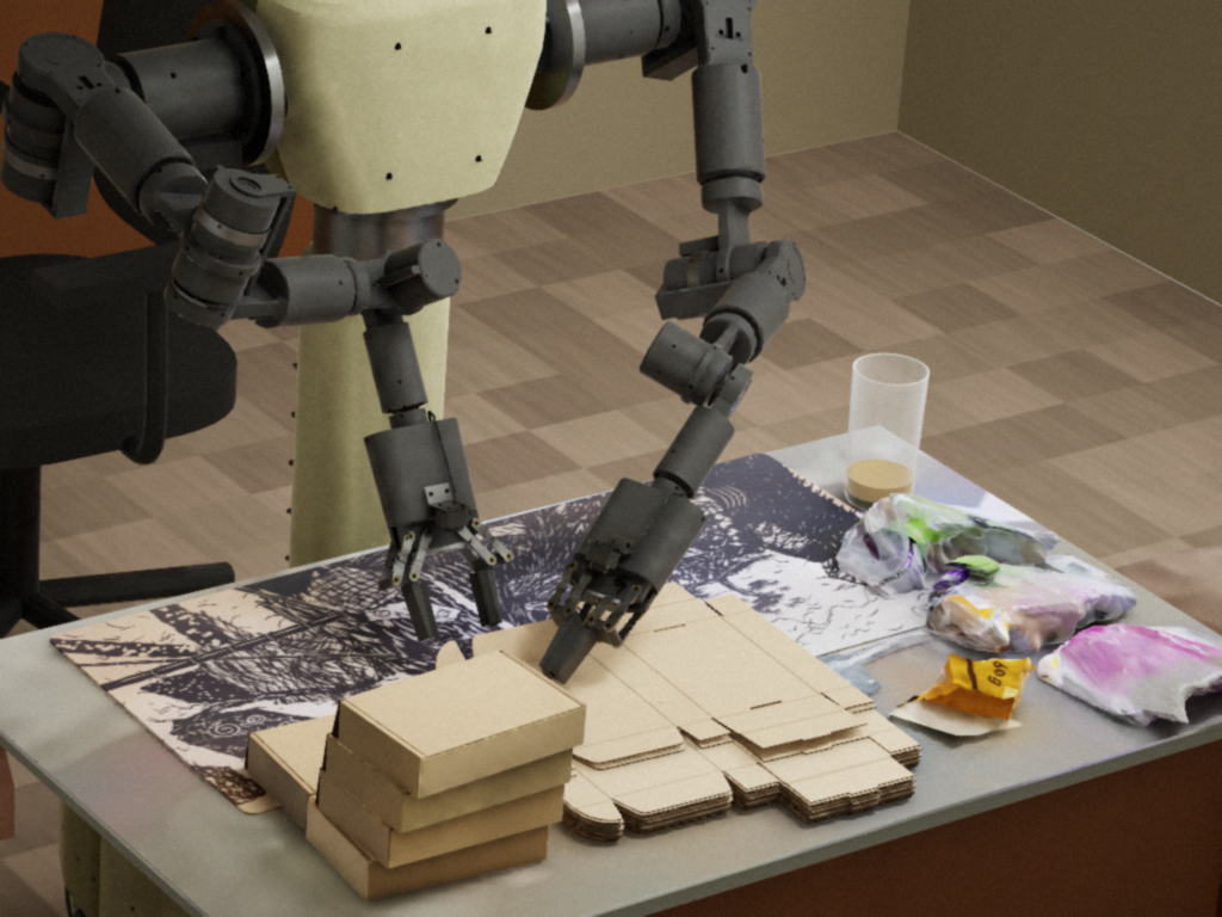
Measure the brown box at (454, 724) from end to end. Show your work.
True span ≈ 20.0 cm
Opposite edges: (358, 755), (566, 690)
Span in pixels = √((566 − 358)² + (755 − 690)²) = 218 px
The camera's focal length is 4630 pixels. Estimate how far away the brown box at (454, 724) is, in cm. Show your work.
Depth = focal length × true span ÷ span in pixels = 4630 × 20.0 ÷ 218 = 424.8 cm
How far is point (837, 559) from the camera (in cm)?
479.5
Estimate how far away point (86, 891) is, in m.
5.055
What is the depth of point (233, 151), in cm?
462.0
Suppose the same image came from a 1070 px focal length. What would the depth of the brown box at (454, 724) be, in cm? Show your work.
Depth = focal length × true span ÷ span in pixels = 1070 × 20.0 ÷ 218 = 98.2 cm
